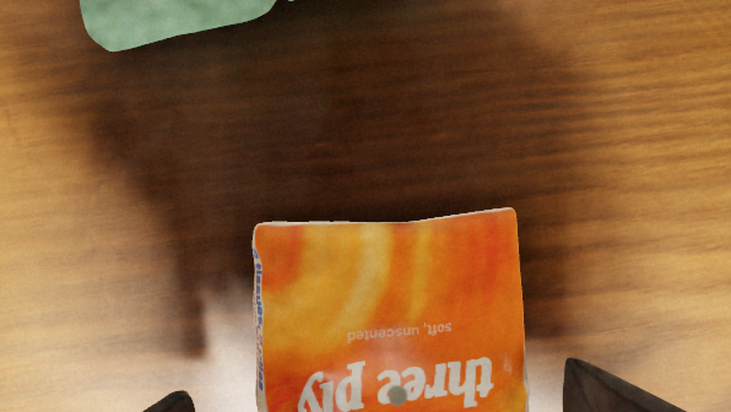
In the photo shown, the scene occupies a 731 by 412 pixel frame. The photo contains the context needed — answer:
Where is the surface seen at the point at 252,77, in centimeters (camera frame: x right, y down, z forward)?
(-2.8, -3.2, 10.7)

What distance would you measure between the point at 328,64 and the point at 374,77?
12 mm

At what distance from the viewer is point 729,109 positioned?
0.106m

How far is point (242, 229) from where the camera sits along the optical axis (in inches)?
4.29

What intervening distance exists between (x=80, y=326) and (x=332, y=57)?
0.094 metres

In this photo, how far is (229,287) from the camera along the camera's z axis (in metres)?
0.110

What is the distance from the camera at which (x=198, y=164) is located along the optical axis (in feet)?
0.356

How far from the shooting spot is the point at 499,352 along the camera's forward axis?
82mm

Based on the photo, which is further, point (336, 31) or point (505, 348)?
point (336, 31)

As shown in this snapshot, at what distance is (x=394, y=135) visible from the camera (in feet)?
0.353

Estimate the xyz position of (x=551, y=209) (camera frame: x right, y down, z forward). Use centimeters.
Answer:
(4.9, 0.1, 10.8)

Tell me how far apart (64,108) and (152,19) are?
1.59 inches

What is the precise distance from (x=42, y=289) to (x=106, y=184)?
3.2 centimetres

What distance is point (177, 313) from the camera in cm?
11.0

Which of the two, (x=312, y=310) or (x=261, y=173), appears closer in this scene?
(x=312, y=310)

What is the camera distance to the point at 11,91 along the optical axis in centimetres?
10.8

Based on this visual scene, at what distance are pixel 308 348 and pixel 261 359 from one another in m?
0.011

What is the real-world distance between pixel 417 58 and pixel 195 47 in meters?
0.056

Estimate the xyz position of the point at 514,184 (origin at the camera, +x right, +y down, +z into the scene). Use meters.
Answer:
(0.039, -0.006, 0.108)

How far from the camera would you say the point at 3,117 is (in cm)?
10.8
